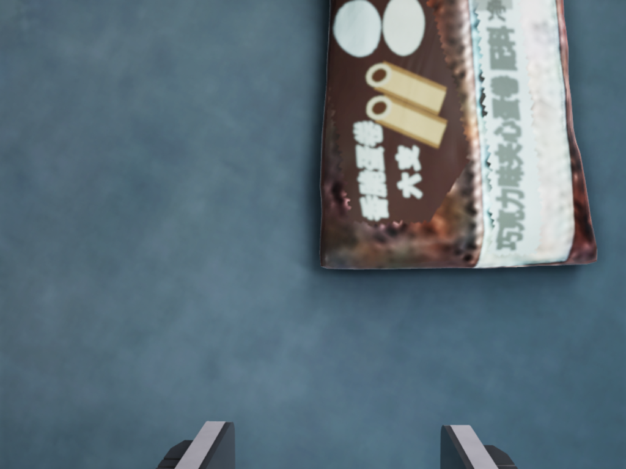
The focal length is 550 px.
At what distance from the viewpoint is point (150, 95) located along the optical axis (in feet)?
0.746

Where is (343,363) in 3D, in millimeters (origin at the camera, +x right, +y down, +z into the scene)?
(12, 50, 215)

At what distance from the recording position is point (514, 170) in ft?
0.642

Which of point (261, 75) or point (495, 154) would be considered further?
point (261, 75)

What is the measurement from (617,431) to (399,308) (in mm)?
92

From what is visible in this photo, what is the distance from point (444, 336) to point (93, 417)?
14.2cm

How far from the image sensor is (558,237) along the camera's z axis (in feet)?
0.648

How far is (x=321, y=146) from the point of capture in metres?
0.214

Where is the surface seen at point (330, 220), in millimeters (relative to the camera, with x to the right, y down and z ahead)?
(7, -5, 208)

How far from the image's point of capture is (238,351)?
8.57 inches

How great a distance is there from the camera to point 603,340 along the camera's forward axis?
0.209 meters

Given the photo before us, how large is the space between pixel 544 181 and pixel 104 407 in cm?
18.8

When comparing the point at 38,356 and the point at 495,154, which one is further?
the point at 38,356

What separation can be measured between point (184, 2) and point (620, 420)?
23.8 centimetres

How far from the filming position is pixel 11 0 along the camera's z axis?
0.234 meters

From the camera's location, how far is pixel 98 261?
22.4cm
